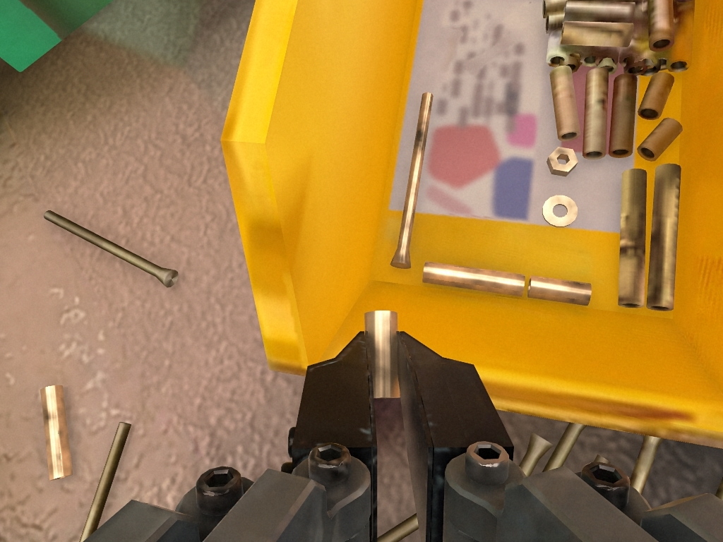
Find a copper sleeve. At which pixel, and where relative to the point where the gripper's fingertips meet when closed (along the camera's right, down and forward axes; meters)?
[449,278], offset (0.028, -0.015, 0.062)

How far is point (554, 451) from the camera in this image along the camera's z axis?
184 mm

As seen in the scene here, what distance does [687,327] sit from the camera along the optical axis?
0.176 metres

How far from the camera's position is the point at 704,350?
163mm

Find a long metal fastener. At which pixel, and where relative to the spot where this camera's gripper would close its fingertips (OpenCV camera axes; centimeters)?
(416, 172), offset (1.7, -5.7, 7.8)

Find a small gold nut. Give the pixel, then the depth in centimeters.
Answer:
(556, 169), 20.4 centimeters

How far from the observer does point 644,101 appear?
20.2cm

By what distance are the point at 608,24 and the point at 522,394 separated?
146 mm

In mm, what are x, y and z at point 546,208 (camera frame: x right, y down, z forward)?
(72, -24, 203)

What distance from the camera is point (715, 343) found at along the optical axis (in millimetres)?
157

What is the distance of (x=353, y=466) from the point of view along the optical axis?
0.067m

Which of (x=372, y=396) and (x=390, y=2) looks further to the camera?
(x=390, y=2)

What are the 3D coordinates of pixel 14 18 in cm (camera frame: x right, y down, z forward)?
(-16.8, -12.2, 25.5)

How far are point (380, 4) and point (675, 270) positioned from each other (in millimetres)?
139

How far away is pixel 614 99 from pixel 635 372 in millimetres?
110

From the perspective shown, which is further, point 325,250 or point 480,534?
point 325,250

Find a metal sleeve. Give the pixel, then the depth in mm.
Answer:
(664, 244), 186 mm

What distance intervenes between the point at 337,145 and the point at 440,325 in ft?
0.229

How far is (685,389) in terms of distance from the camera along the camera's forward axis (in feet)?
0.495

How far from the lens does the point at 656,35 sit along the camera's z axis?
0.195m

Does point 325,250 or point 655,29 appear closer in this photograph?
point 325,250
